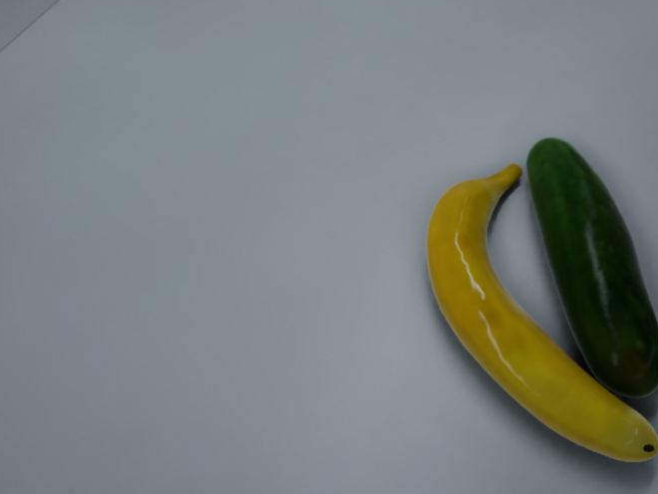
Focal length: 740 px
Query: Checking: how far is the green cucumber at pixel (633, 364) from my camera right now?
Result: Around 0.368m
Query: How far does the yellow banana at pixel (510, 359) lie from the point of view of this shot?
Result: Around 0.379m
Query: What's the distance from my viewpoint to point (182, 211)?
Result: Around 0.496m
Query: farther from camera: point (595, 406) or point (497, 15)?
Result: Point (497, 15)
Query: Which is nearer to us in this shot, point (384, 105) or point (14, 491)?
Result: Point (14, 491)
